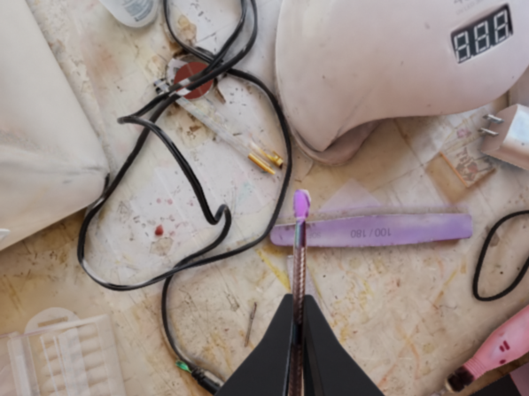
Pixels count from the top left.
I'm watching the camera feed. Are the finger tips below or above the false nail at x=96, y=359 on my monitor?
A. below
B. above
B. above
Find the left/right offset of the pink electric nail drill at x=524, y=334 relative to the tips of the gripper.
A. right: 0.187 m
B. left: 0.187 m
A. right: 0.187 m
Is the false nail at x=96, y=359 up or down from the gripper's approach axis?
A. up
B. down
B. down
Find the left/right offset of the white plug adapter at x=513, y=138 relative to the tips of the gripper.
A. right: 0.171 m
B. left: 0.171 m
A. right: 0.171 m
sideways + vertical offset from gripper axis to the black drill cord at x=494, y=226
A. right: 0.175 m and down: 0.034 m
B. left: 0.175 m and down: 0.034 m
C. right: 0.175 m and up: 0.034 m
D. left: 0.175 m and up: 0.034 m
A. right: 0.175 m and down: 0.034 m
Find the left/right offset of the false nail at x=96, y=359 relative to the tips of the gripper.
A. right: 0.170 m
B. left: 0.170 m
B. left: 0.170 m
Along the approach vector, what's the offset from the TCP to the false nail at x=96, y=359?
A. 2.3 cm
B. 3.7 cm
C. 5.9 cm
C. 5.9 cm
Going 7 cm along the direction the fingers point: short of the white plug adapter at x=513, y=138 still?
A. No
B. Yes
B. Yes
